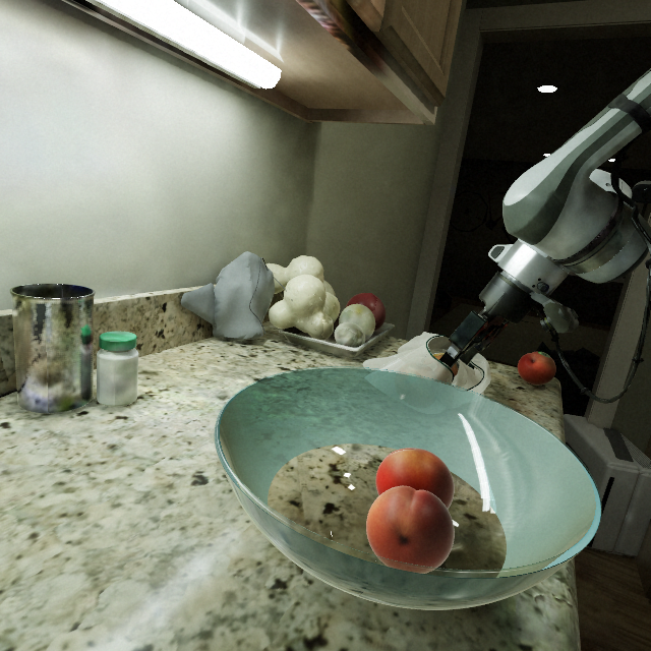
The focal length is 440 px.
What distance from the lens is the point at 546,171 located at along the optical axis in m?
0.51

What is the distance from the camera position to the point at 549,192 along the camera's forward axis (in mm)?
496

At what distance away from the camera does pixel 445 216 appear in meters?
2.18

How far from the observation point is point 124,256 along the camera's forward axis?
67.7 centimetres

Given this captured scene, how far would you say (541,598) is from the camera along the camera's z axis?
0.34 metres

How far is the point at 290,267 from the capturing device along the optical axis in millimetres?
968

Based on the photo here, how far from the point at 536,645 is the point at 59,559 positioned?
1.121ft

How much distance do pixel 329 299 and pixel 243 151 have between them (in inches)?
13.61

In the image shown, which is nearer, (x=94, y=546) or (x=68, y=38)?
(x=94, y=546)

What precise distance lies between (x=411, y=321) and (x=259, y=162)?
5.156 ft

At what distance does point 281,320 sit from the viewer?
2.878 ft

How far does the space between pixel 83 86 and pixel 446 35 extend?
62.3cm

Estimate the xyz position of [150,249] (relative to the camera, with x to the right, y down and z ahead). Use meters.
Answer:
(-0.287, -0.124, 0.717)

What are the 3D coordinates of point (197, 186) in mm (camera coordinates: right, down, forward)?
(-227, -247, 780)

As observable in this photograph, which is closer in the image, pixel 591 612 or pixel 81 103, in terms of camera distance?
pixel 81 103

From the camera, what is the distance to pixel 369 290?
1697mm

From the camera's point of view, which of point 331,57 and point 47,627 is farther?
point 331,57
